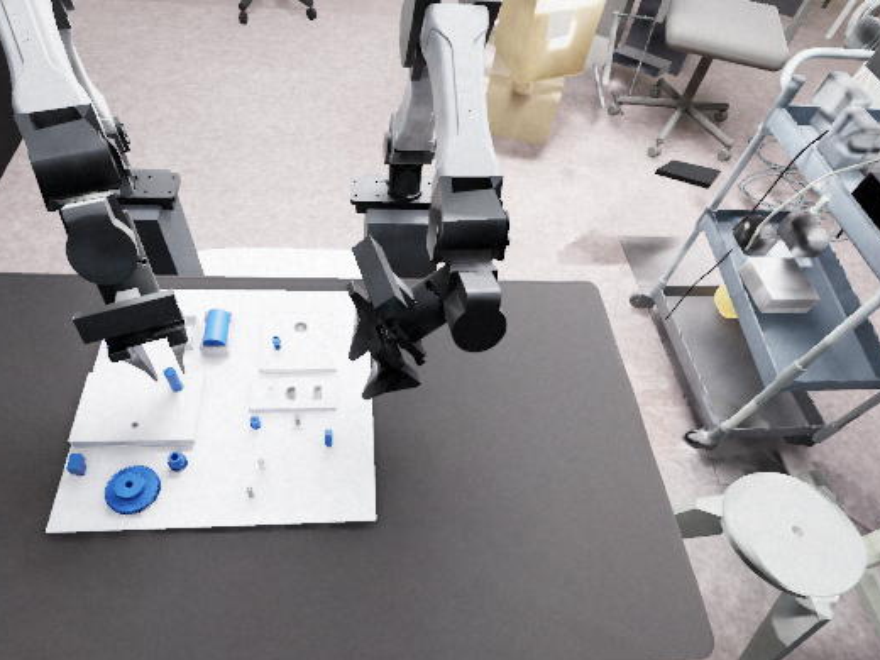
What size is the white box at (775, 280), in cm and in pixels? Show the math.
Actual size: about 17.9 cm
Endpoints: (761, 257), (794, 312)
Size in the image = sqrt((794 - 761)^2 + (312 - 257)^2) = 64 px
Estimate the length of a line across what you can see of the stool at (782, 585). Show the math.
Actual size: about 35.1 cm
Endpoints: (756, 474), (797, 647)
Size in the image = sqrt((797 - 756)^2 + (647 - 474)^2) = 178 px
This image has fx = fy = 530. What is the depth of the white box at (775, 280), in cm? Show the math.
Distance = focal length * actual size / size in the image = 530 * 17.9 / 64 = 148.2 cm
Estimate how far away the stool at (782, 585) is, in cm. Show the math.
Distance = focal length * actual size / size in the image = 530 * 35.1 / 178 = 104.5 cm
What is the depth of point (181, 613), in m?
0.594
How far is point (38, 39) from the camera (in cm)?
49.7
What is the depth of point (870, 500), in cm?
164.2
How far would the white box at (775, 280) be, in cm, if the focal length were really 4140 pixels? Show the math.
Distance = focal length * actual size / size in the image = 4140 * 17.9 / 64 = 1157.9 cm
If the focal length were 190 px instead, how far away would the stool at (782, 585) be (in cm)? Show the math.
Distance = focal length * actual size / size in the image = 190 * 35.1 / 178 = 37.5 cm
